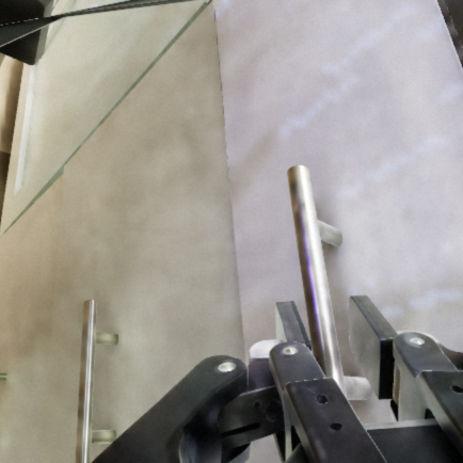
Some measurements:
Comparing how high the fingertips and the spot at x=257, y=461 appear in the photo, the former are higher.
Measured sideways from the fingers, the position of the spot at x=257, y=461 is 0.022 m to the left.
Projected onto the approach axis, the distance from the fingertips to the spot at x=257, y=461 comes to 0.037 m.
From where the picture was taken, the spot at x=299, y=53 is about 0.281 m away.
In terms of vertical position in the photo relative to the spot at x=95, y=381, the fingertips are further up.
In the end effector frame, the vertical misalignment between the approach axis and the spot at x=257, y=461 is 0.098 m down.
